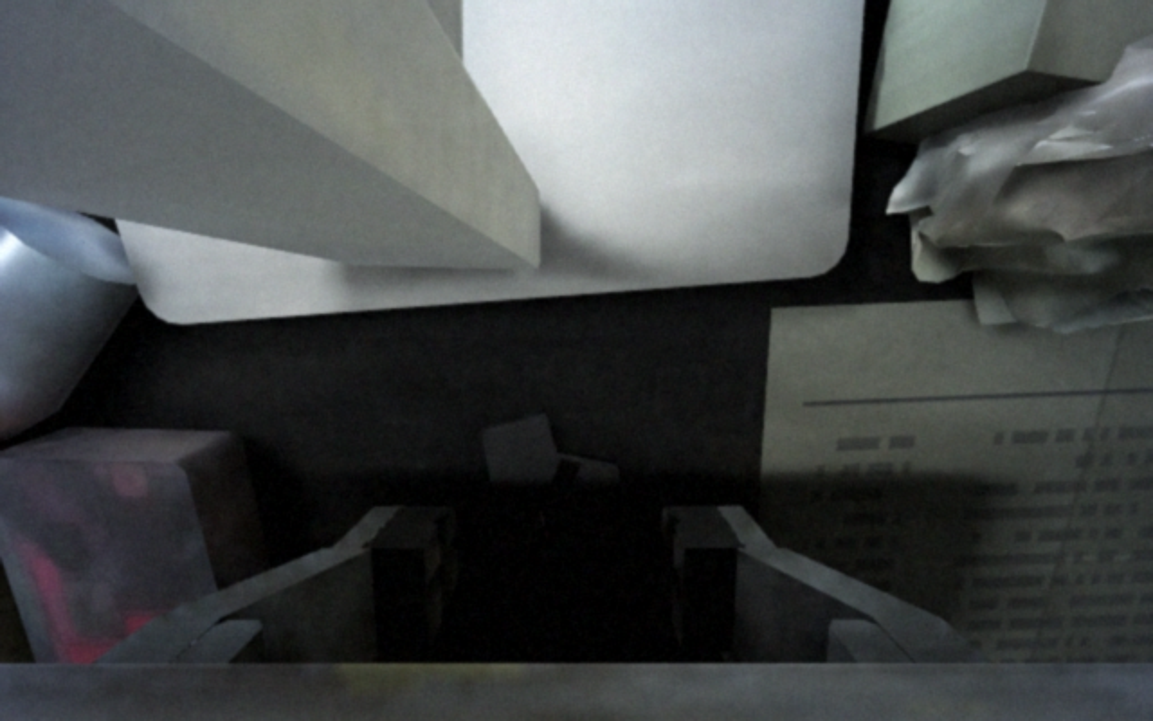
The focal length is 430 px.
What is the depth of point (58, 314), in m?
0.070
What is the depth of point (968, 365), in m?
0.088
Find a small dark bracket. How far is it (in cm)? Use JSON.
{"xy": [519, 462], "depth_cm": 9.1}
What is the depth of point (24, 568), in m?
0.084
